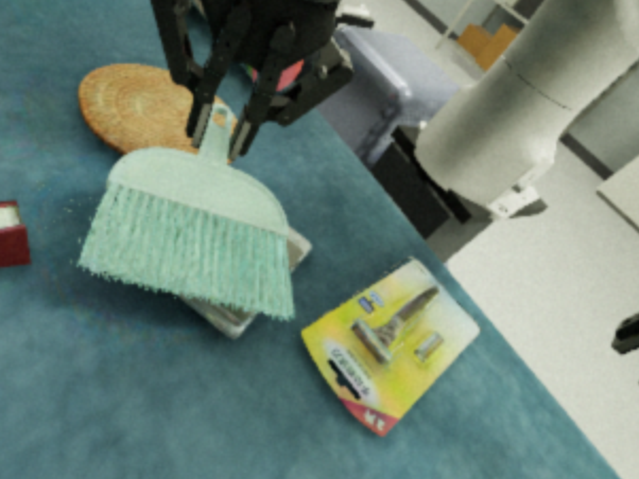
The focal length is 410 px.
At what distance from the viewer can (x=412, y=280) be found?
0.416 meters

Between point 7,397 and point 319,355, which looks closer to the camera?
point 7,397

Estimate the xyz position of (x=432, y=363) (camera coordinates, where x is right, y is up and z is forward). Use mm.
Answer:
(92, -107, 357)

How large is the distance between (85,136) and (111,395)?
0.752 ft

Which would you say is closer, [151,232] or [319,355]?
[151,232]

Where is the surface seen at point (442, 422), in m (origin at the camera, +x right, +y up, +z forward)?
(0.094, -0.146, 0.329)

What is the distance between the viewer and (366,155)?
76.1 cm

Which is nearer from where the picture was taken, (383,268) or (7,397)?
(7,397)

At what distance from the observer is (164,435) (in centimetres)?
22.2

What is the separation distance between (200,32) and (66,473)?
0.536 meters

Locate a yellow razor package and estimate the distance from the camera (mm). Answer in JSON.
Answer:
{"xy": [366, 344], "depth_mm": 325}

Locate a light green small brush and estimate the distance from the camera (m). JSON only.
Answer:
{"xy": [202, 263], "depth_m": 0.235}

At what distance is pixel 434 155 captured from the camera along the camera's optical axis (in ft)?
1.856

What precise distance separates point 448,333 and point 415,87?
452 mm

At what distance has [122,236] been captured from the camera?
218mm

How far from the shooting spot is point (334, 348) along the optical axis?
0.316 meters

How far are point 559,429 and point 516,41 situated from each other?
0.406 m

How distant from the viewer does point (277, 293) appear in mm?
248

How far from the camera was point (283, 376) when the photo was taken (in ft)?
0.937
